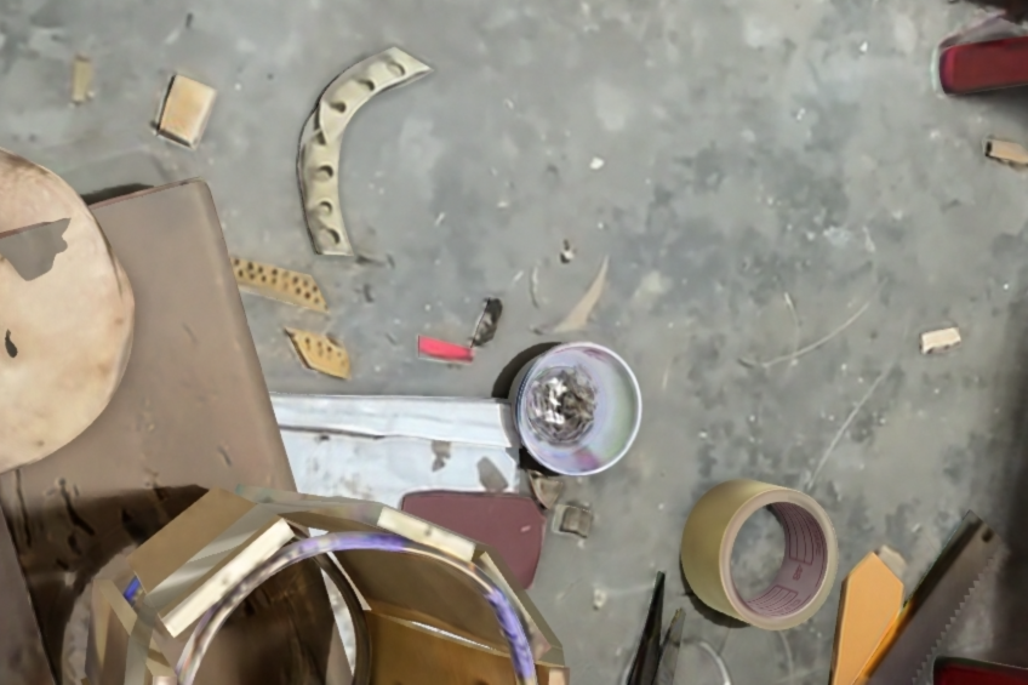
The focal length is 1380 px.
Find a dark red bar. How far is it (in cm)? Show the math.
Location: (986, 60)
Edge pixels: (981, 41), (988, 89)
Span in pixels = √((988 − 981)² + (89 − 41)²) = 49 px
Real span ≈ 3.7 cm
Depth = focal length × real span / span in pixels = 1380 × 3.7 / 49 = 104.2 cm
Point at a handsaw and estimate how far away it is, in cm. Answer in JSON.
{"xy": [904, 651], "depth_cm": 105.9}
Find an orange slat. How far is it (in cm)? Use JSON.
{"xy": [868, 617], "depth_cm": 105.2}
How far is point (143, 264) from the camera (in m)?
0.792
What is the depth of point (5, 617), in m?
0.839
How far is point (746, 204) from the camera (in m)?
1.035
